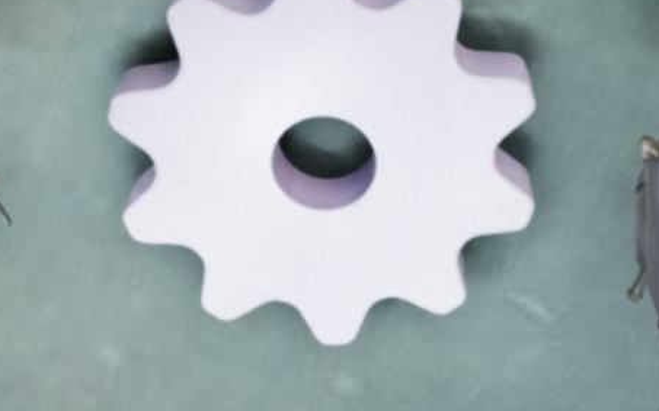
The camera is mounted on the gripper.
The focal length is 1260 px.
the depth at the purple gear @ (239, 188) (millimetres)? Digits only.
159
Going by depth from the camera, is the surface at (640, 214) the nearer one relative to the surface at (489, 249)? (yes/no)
yes
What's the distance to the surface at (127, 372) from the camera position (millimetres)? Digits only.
185
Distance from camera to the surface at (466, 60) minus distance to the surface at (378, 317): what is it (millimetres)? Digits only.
-24
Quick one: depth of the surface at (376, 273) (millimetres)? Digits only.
164
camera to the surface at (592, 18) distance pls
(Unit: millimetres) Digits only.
156
